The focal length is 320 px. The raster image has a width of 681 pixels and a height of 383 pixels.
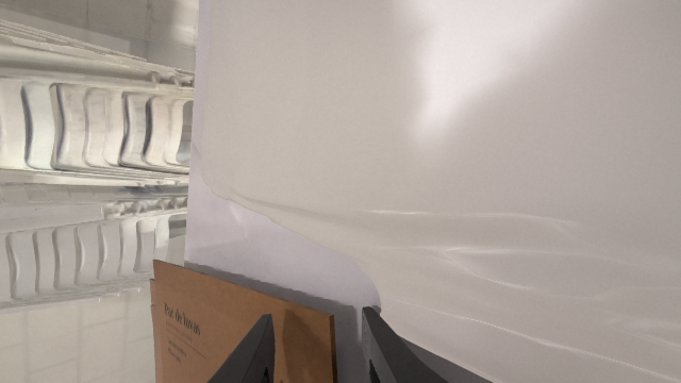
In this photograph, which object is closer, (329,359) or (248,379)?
(248,379)

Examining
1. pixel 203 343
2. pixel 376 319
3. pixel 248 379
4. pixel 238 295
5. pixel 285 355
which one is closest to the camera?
pixel 248 379

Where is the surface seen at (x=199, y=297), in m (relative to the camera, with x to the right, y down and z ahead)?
(-0.073, 0.054, 0.165)

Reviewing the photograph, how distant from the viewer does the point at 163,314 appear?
208 mm

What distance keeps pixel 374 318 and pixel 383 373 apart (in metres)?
0.019

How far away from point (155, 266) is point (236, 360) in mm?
170

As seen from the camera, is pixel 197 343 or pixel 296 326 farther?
pixel 197 343

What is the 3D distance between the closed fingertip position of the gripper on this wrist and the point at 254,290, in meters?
0.034

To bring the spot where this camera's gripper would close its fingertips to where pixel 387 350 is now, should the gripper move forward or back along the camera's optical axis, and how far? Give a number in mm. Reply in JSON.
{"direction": "back", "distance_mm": 29}

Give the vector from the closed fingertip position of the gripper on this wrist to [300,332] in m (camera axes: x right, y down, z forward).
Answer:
(-0.006, 0.003, 0.001)

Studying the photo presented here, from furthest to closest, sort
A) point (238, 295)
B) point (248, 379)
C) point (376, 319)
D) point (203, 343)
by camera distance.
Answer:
point (203, 343), point (238, 295), point (376, 319), point (248, 379)

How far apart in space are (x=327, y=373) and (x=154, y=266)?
0.167 metres

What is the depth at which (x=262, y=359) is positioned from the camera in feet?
0.268

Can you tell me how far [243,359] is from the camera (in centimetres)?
7.3

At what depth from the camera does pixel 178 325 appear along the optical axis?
0.190m

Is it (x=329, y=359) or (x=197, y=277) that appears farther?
(x=197, y=277)

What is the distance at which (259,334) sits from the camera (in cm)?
8.5

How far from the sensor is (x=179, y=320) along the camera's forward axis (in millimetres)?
188

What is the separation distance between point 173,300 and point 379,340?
0.161 meters

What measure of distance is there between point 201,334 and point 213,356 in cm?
1.5

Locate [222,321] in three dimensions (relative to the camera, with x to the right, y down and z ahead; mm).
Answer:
(-54, 60, 147)

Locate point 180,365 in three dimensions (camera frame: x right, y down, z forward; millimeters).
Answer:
(-95, 103, 191)

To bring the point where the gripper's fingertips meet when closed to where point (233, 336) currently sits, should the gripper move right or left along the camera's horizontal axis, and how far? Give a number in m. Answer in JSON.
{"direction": "left", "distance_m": 0.039}

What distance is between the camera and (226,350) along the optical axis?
0.146 meters

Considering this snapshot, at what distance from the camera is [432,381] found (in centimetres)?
6.2

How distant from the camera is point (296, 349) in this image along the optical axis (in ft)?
0.349
